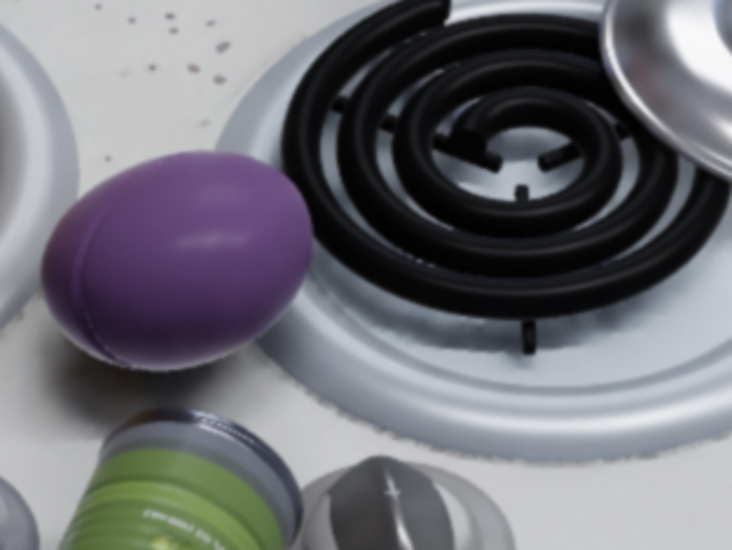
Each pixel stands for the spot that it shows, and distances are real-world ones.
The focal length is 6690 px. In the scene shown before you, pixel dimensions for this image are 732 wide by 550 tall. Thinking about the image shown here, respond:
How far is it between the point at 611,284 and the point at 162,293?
0.336 ft

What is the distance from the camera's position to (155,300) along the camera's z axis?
1.399m

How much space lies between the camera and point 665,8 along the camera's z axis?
4.872 ft

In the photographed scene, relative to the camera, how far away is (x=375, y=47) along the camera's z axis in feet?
4.894

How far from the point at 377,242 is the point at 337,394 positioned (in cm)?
3.6

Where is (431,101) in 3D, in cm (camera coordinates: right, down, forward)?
(1.4, -3.8, 147.6)

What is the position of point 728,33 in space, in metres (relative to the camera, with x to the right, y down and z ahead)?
(0.080, -0.053, 1.477)

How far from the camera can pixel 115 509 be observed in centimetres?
135.4

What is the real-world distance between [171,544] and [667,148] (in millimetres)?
179

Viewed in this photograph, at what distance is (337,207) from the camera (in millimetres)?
1452

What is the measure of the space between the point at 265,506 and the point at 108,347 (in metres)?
0.065

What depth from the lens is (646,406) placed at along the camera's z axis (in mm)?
1424

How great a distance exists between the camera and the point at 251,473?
1365 mm

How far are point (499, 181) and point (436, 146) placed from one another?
1.6 centimetres

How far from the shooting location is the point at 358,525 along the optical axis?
1.390m

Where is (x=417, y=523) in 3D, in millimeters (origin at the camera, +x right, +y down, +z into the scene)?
(11, 51, 1387)

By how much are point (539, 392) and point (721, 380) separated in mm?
39

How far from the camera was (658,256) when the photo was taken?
144.1 centimetres
